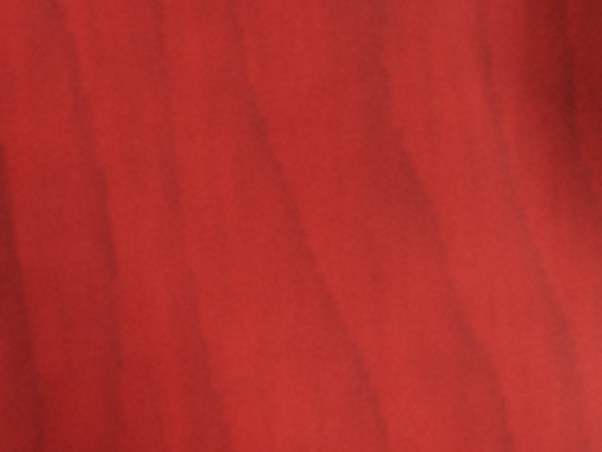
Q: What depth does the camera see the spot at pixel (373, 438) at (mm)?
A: approx. 65 millimetres
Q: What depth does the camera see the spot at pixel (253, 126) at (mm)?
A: approx. 61 millimetres
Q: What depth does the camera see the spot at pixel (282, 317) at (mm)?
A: approx. 63 millimetres
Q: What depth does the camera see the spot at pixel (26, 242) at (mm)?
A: approx. 64 millimetres
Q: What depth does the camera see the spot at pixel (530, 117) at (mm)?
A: approx. 59 millimetres
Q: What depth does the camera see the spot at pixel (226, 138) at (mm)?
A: approx. 61 millimetres
